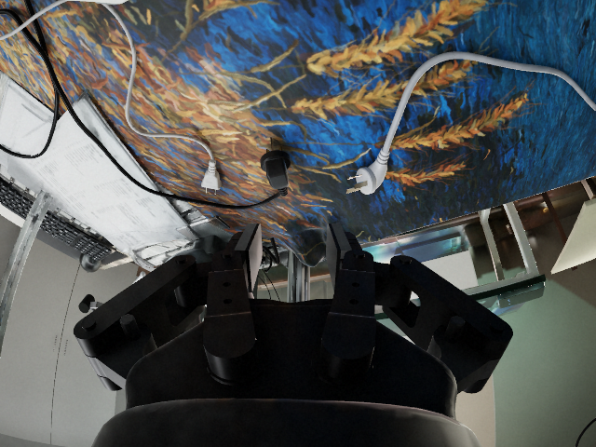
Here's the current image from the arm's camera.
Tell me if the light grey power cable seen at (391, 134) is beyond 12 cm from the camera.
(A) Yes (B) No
A
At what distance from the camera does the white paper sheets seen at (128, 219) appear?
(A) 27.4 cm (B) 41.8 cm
B
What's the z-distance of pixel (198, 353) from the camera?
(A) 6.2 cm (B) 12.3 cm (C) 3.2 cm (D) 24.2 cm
A
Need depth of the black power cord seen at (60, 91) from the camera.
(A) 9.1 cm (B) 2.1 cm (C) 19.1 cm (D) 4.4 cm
C
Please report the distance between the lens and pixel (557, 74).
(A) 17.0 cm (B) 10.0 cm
A
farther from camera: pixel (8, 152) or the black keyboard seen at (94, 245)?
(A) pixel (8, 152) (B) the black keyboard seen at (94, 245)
B
